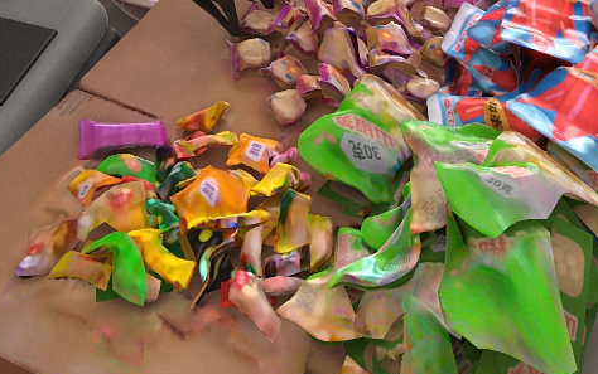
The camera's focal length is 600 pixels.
The depth of the green packet at pixel (362, 146) is 0.641 m.
The large packet at pixel (387, 304) and the point at (488, 116) differ in depth, and the closer of them is the large packet at pixel (387, 304).
The point at (579, 39) is at a depth of 0.660 m.
From where the picture was taken, the point at (194, 117) is about 0.693 m away.
From where the picture was taken, the point at (299, 39) is about 0.739 m away.
The vector from the large packet at pixel (387, 304) to the green packet at pixel (362, 146) has a length of 0.196 m.
